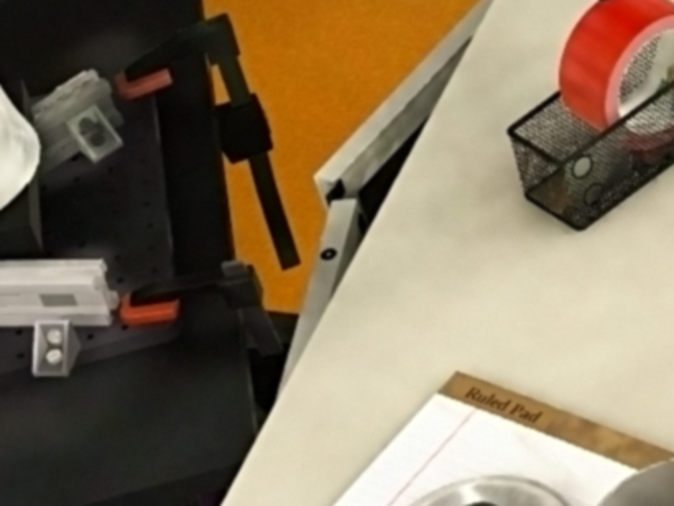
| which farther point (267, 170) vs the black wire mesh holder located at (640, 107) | Point (267, 170) |
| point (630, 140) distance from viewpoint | 8 ft |
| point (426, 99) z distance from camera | 9 ft |
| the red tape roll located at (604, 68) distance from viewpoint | 8 ft |
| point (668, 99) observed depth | 8 ft |
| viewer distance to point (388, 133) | 9 ft |
